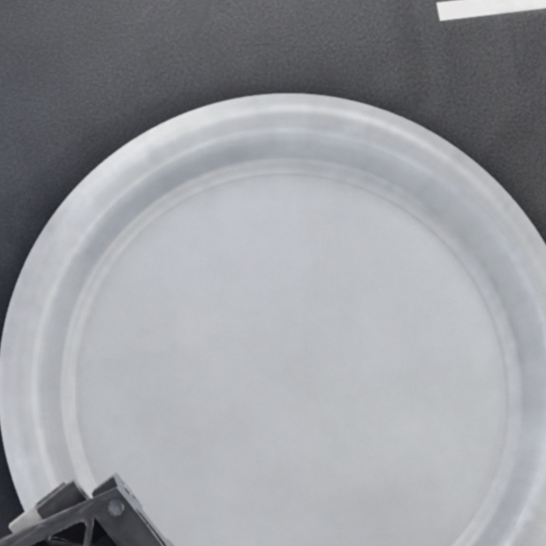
- Estimate how far from the lens the spot at column 33, row 39 is. Use cm.
- ~93.5 centimeters
- Estimate how far from the lens the spot at column 330, row 221 is. Use cm.
- ~94.7 centimeters
- Estimate how far from the lens the spot at column 407, row 339 is. Use cm.
- ~94.5 centimeters
- Estimate how far from the lens the spot at column 86, row 157 is. Use cm.
- ~93.1 centimeters
- Estimate how far from the lens the spot at column 294, row 32 is. Use cm.
- ~95.9 centimeters
- Estimate how far from the lens the spot at column 438, row 36 is. Use cm.
- ~97.3 centimeters
- Range to the spot at column 519, row 250, in cm?
- ~94.4 centimeters
